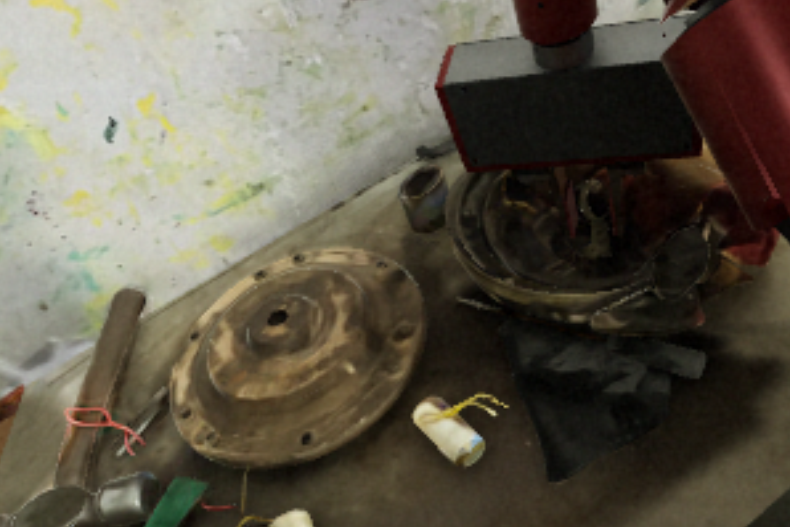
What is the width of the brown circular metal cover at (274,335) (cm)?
21.6 cm

